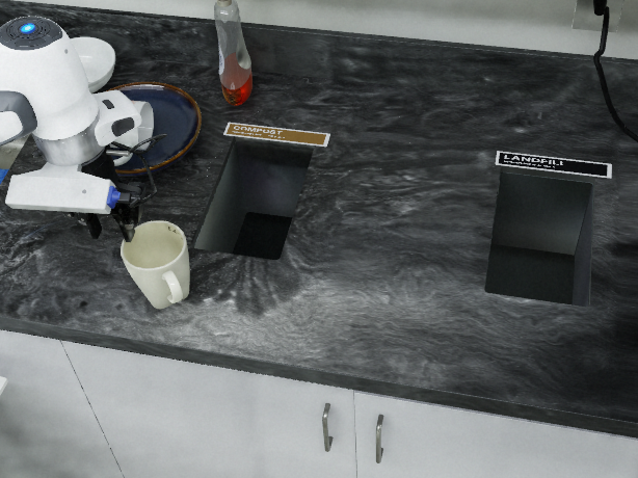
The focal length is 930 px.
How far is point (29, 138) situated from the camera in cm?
163.2

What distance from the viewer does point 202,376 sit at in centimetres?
140.2

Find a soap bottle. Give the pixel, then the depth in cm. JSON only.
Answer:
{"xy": [236, 71], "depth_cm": 160.6}

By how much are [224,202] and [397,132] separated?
0.319 meters

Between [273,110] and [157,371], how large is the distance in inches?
20.18

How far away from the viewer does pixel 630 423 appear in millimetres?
1231

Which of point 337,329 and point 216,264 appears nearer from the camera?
point 337,329

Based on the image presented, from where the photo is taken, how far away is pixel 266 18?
5.362 ft

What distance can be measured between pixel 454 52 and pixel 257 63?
0.362 m

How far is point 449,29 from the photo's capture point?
5.153 ft

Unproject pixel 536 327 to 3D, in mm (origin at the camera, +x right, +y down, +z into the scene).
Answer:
(308, 126, 1330)

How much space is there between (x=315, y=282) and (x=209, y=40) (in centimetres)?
54.6

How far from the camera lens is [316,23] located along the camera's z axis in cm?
162.0

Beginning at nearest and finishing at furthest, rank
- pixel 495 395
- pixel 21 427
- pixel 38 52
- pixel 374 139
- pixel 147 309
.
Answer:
pixel 38 52
pixel 495 395
pixel 147 309
pixel 374 139
pixel 21 427

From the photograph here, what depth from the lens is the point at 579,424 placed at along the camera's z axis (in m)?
1.260

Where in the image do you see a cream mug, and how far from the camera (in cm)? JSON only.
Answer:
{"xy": [167, 275], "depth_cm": 128.9}

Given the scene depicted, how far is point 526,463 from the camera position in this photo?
1381 millimetres

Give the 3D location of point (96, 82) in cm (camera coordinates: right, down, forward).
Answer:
(-39.5, -27.7, 164.7)

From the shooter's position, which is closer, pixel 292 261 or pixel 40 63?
pixel 40 63
